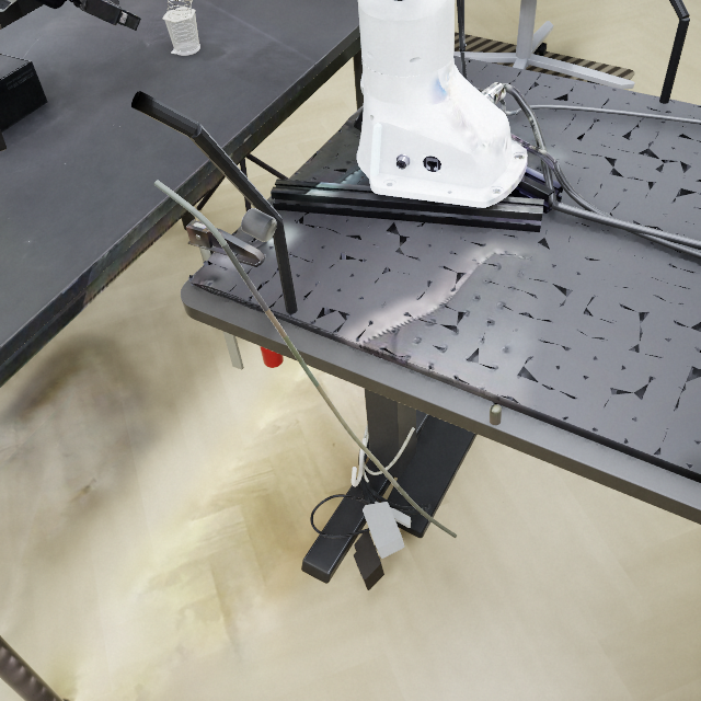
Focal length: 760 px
How far into the scene is the black box at pixel x=19, y=96, counting from the camera?
a) 1.3m b) 5.3m c) 2.6m
a) 1.3m
What's the distance from my viewpoint to pixel x=222, y=549?
a) 0.8m b) 1.5m
b) 1.5m
At what distance from the camera does pixel x=659, y=242 appear?
a) 0.9m b) 2.0m
a) 0.9m
